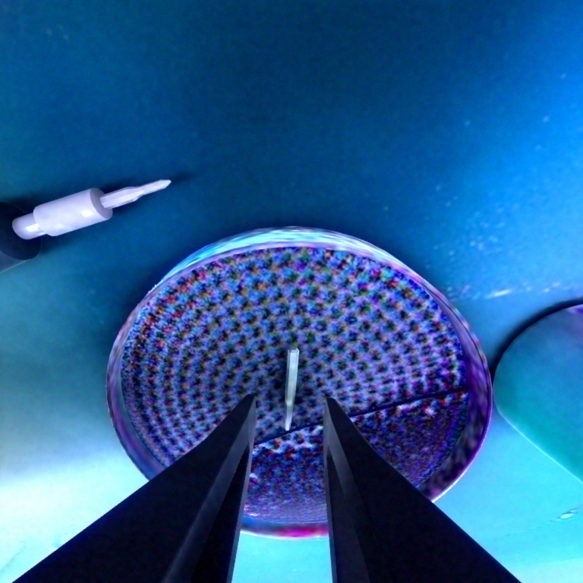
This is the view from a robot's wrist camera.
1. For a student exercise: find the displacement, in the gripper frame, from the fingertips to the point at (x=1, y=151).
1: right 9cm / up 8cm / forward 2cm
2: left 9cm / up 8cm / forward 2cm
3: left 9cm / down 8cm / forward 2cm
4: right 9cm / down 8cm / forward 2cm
2
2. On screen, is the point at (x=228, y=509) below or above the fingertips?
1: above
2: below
2
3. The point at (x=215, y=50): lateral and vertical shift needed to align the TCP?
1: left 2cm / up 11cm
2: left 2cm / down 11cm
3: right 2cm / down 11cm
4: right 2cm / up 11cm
1
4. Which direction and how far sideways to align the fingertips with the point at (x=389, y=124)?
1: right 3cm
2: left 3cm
1
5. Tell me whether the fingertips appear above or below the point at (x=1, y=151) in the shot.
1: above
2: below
2
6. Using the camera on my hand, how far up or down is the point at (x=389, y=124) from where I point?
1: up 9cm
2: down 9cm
1
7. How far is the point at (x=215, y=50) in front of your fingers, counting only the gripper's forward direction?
2cm
